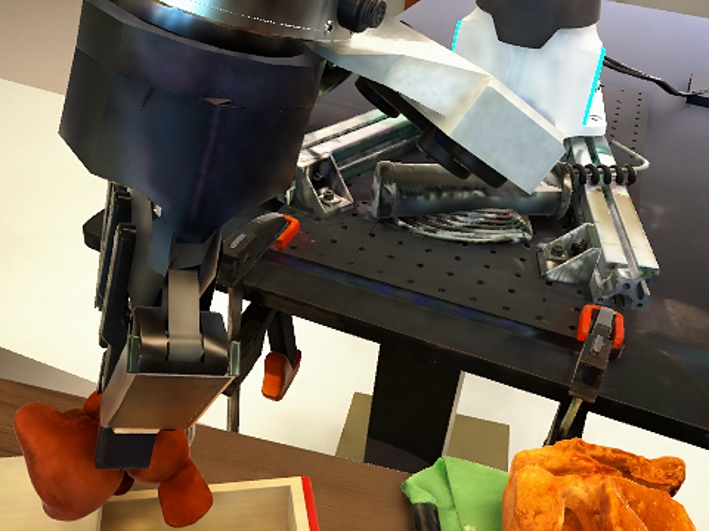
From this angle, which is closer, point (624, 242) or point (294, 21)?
point (294, 21)

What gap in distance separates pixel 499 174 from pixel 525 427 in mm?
1436

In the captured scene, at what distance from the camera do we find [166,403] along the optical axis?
0.752ft

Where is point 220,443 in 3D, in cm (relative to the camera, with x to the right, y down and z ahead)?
(-9.4, 12.5, 51.1)

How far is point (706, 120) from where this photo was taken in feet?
3.168

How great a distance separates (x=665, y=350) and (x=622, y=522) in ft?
0.650

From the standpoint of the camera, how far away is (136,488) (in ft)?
1.551

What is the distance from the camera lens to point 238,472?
492 millimetres

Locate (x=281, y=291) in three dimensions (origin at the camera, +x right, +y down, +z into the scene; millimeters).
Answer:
(-57, 20, 566)

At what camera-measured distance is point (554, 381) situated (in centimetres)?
50.9

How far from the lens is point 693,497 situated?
145.2cm

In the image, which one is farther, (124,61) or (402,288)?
(402,288)

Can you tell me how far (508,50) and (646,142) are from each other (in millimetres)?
291

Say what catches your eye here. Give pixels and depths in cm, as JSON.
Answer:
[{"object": "plush toy", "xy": [58, 456], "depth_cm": 27.7}]

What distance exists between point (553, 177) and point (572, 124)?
108 mm

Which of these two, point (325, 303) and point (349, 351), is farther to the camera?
point (349, 351)

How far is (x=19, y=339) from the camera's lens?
64.12 inches

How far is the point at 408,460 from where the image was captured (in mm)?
706
